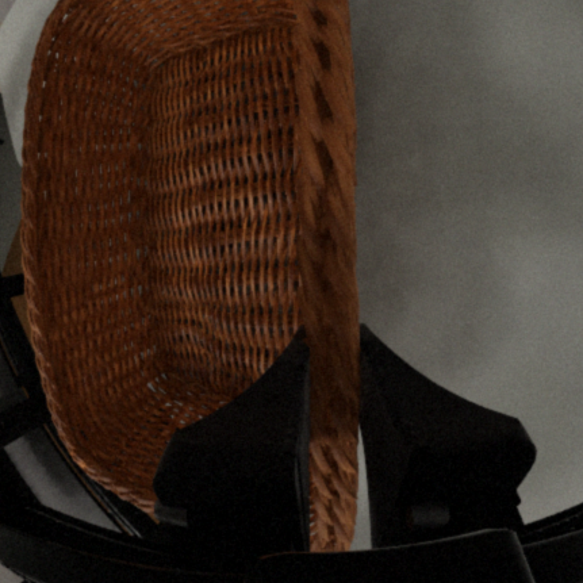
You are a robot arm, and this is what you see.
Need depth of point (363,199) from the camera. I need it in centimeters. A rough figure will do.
About 17 cm.
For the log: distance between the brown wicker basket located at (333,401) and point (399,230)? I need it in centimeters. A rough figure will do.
About 11 cm.
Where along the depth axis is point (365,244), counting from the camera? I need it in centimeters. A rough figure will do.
About 17 cm.
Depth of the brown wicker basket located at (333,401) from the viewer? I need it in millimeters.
About 88 mm.
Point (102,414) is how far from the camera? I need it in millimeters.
About 187 mm.
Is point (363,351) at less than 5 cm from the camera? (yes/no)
No.
